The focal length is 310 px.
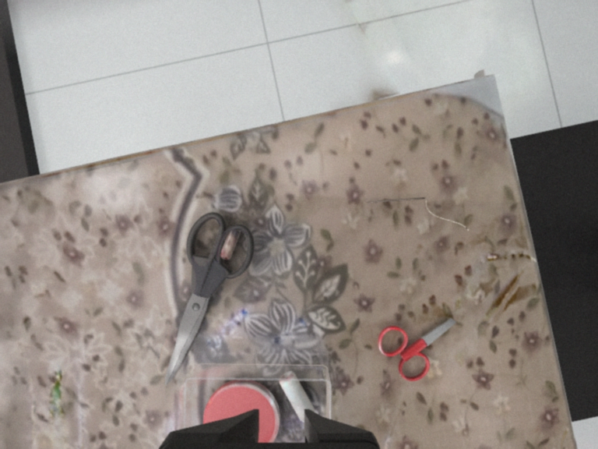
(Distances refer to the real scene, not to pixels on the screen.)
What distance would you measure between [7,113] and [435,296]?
1193 mm

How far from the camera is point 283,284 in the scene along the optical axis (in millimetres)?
200

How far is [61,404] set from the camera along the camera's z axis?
19.9 cm

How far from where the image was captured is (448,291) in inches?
7.82

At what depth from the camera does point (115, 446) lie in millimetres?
198

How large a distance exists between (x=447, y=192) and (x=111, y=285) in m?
0.23

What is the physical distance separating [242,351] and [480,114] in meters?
0.22

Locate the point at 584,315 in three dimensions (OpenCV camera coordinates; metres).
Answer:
(0.598, 0.190, 0.644)

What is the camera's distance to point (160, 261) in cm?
20.1

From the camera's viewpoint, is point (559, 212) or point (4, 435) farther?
point (559, 212)

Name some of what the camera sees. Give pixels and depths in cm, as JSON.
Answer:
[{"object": "black handled scissors", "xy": [205, 279], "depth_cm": 19.3}, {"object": "small red handled scissors", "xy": [412, 351], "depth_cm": 19.4}]

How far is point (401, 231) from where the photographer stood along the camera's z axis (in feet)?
0.66

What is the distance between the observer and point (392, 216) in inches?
7.88

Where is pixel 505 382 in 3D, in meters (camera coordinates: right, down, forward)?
(0.133, 0.101, 0.197)

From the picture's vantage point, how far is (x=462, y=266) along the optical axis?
199 millimetres

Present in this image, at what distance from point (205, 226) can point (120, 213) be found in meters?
0.06

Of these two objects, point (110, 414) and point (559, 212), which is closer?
point (110, 414)
